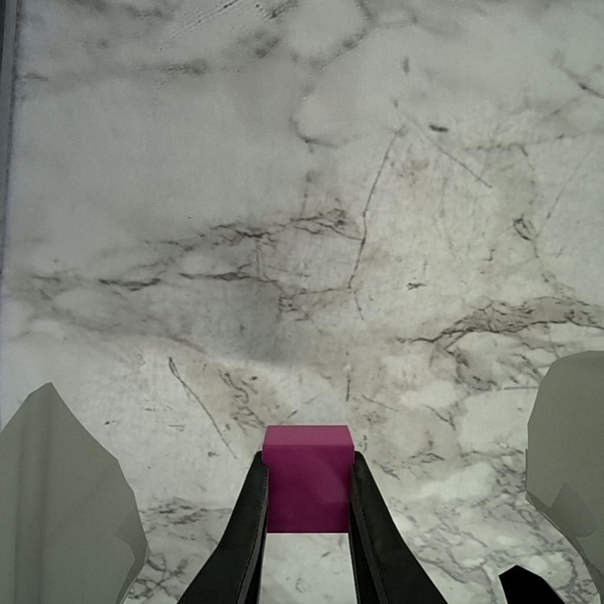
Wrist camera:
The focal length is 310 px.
The spot at (x=486, y=455) — depth, in metres? Just the number.

0.158

When you look at this photo, can you tell me which of the two, the magenta block seen at (x=307, y=479) or the spot at (x=104, y=444), is positioned farther away from the camera that took it?

spot at (x=104, y=444)

Verify: the spot at (x=303, y=164) has smaller depth from the camera than the spot at (x=404, y=567).

No.

What's the z-distance of the spot at (x=253, y=92) from the camera, in metres? Just the number.

0.144

what depth is the spot at (x=531, y=176) at
(Unit: metres) Just the number.

0.147

distance camera the spot at (x=283, y=226)
(Unit: metres) Just the number.

0.149

